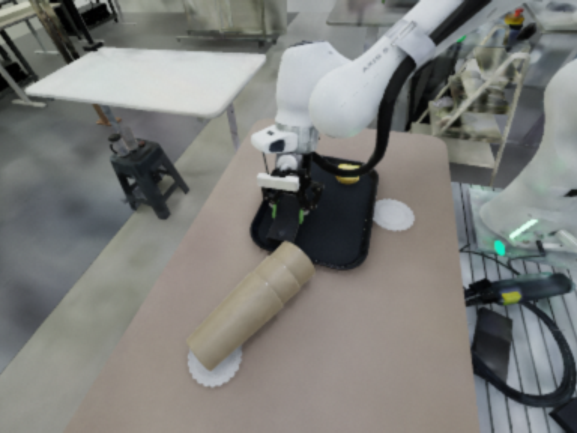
From where the picture was taken, the brown cup @ (278, 275) is about 47 cm away.
Comparing how far the shelf rack @ (483, 157) and the dark rounded cylinder @ (511, 293) are from the camera, the nearer is the dark rounded cylinder.
The dark stool @ (146, 179) lies at roughly 157 cm from the camera.
Looking through the camera, the spot at pixel (316, 113) is about 38 cm away.
Measured point to point, the shelf rack @ (483, 157) and the dark rounded cylinder @ (511, 293) are 149 cm apart.
